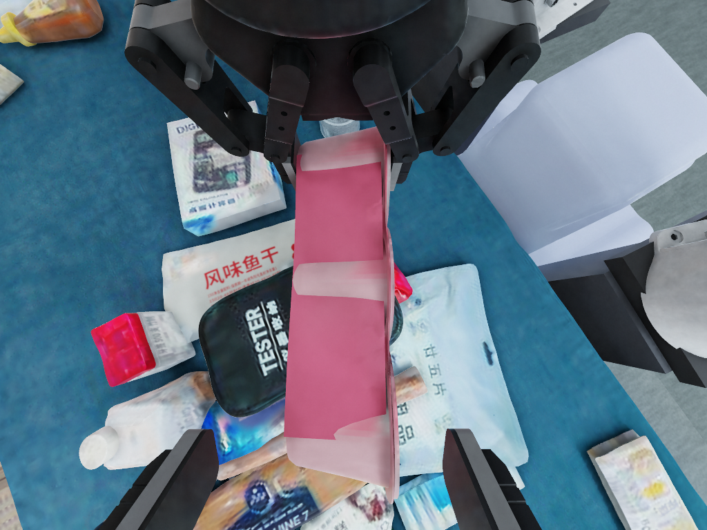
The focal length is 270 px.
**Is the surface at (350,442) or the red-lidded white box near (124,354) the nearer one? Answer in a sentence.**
When the surface at (350,442) and the red-lidded white box near (124,354) are compared by distance to the camera, the closer is the surface at (350,442).

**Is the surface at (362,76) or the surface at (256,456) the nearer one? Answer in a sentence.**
When the surface at (362,76) and the surface at (256,456) are compared by distance to the camera, the closer is the surface at (362,76).

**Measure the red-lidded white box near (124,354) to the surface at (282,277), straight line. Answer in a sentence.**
A straight line from the red-lidded white box near (124,354) to the surface at (282,277) would be 0.171 meters long.

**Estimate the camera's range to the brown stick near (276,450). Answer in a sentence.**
The brown stick near (276,450) has a depth from the camera of 0.287 meters.

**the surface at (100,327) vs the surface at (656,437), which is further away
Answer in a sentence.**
Of the surface at (100,327) and the surface at (656,437), the more distant from the viewpoint is the surface at (656,437).

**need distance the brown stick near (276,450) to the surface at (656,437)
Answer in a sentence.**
Between the brown stick near (276,450) and the surface at (656,437), the distance is 0.449 meters.

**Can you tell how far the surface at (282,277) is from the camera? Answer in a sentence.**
In this image, the depth of the surface at (282,277) is roughly 0.291 meters.

